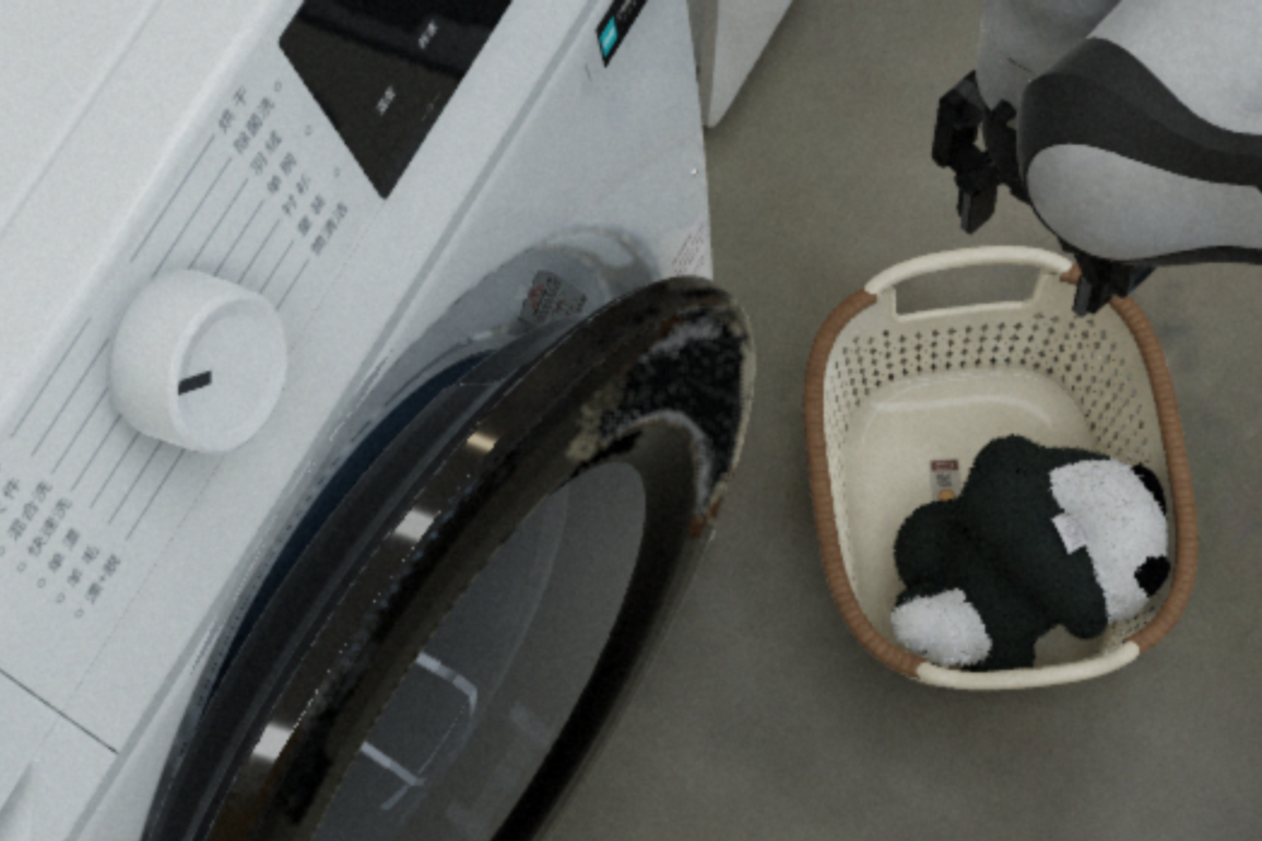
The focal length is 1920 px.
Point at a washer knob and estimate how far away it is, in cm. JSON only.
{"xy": [198, 348], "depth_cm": 57.7}
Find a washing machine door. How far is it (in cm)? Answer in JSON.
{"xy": [453, 639], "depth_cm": 79.3}
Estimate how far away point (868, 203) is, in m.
1.444
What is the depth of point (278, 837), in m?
0.703
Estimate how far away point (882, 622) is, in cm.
134.0
